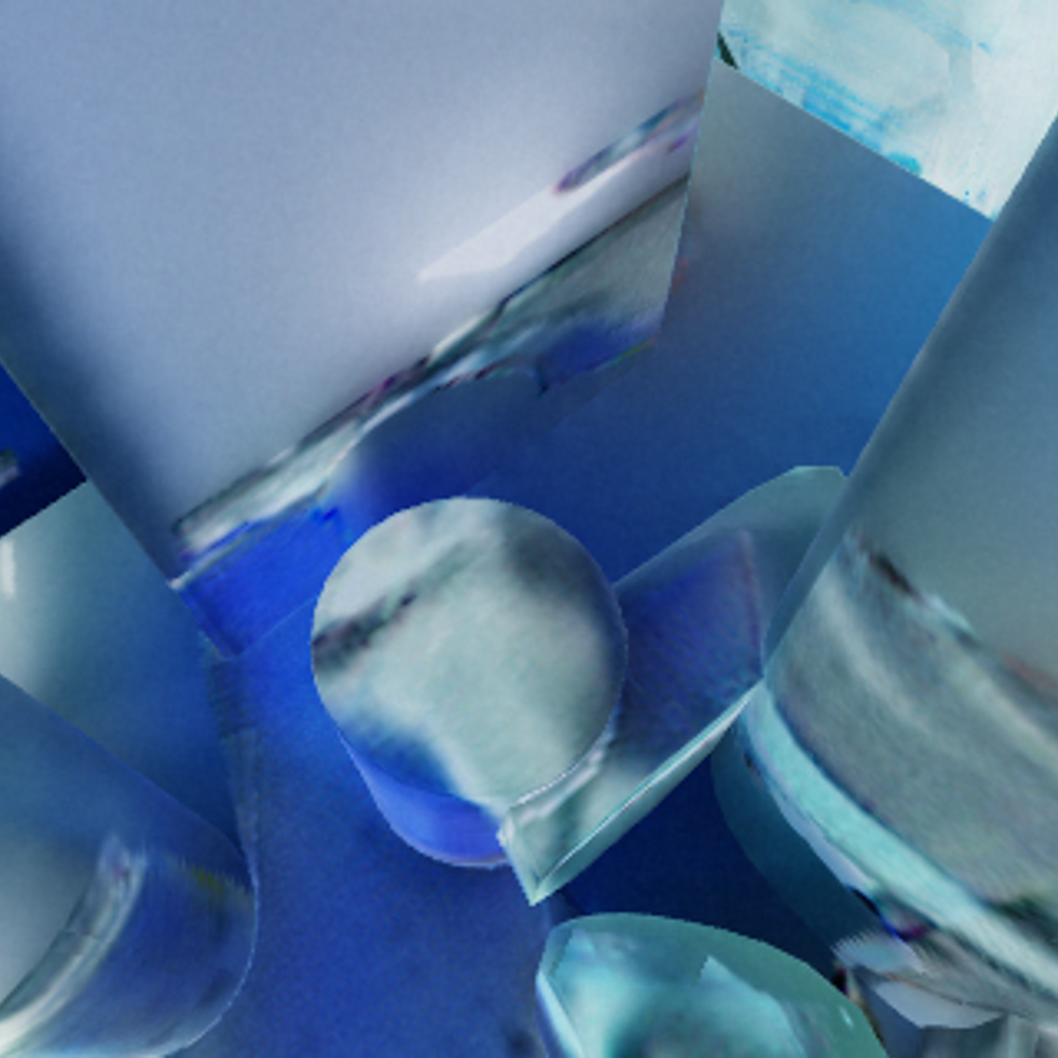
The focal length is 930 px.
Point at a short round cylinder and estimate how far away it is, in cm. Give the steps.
Pixel: (471, 652)
Edge pixels: (367, 783), (563, 529)
Span in pixels = sqrt((563 - 367)**2 + (783 - 529)**2) = 321 px
True span ~ 4.7 cm
Depth = focal length * true span / span in pixels = 930 * 4.7 / 321 = 13.6 cm
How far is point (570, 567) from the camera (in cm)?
13.7
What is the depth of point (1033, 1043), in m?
0.125
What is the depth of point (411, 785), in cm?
12.3
